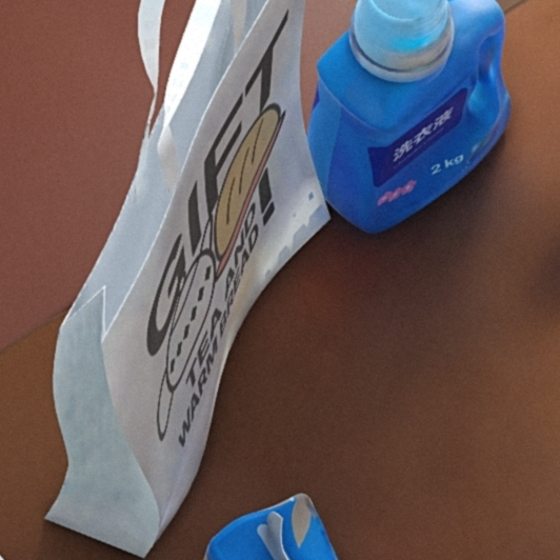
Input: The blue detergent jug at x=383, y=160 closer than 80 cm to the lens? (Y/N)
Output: N.
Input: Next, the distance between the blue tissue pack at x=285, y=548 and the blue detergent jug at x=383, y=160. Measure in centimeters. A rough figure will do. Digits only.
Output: 26
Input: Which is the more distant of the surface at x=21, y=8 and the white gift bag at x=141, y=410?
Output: surface at x=21, y=8
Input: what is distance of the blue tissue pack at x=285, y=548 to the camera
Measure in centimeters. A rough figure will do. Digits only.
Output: 169
